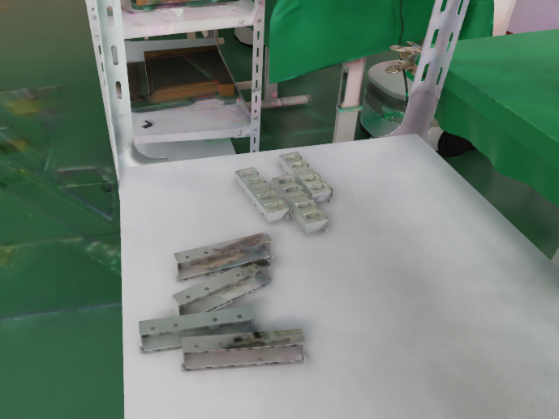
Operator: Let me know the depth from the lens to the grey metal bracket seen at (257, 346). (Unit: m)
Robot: 0.44
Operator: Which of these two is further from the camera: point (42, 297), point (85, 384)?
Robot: point (42, 297)
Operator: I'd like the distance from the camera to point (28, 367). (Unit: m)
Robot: 1.22
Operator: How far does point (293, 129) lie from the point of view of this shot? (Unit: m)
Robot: 2.52
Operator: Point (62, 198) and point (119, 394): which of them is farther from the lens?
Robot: point (62, 198)
